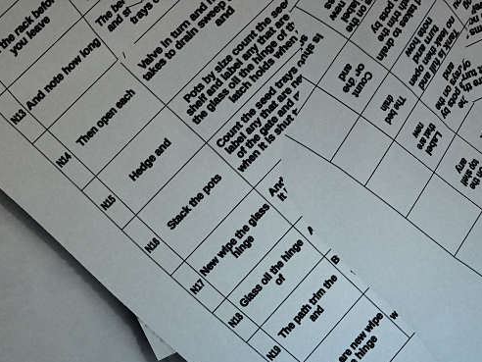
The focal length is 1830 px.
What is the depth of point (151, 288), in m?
0.50
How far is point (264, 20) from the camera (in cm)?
52.1
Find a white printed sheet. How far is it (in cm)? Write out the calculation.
Pixel: (135, 213)
Endpoints: (102, 284), (301, 70)
Apparent span = √((301 − 102)² + (284 − 70)²) = 292 px
Actual span ≈ 8.4 cm
Depth = focal length × actual span ÷ apparent span = 1830 × 8.4 ÷ 292 = 52.6 cm
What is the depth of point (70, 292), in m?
0.50
